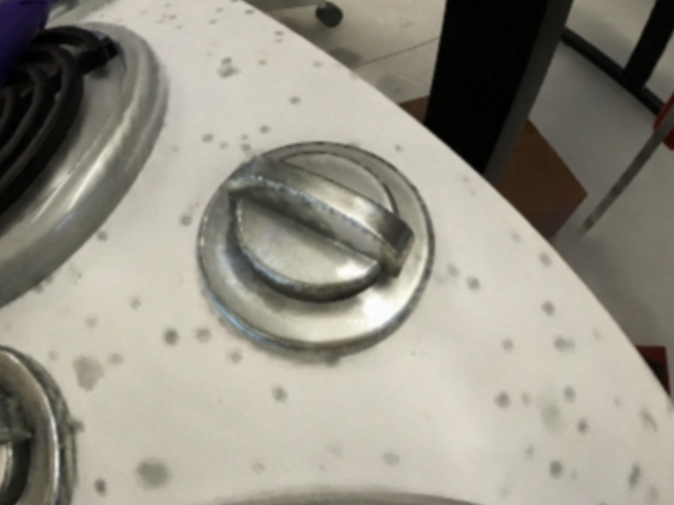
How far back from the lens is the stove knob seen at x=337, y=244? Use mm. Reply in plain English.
The distance between the camera and the stove knob seen at x=337, y=244 comes out to 79 millimetres.

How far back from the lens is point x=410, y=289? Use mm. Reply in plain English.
The distance between the camera and point x=410, y=289 comes out to 82 millimetres.

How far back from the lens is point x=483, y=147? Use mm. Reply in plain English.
The distance between the camera and point x=483, y=147 comes out to 324 millimetres.

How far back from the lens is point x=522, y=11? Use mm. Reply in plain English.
The distance between the camera and point x=522, y=11 comes out to 214 millimetres.

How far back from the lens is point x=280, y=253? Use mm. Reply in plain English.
The distance between the camera and point x=280, y=253 comes out to 78 millimetres.

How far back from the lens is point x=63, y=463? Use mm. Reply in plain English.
The distance between the camera and point x=63, y=463 comes out to 63 millimetres.

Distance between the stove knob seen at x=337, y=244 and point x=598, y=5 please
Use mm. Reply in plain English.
A straight line from the stove knob seen at x=337, y=244 to point x=598, y=5 would be 1921 millimetres long.

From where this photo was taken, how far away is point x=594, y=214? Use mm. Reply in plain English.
From the lens, point x=594, y=214 is about 158 millimetres away.

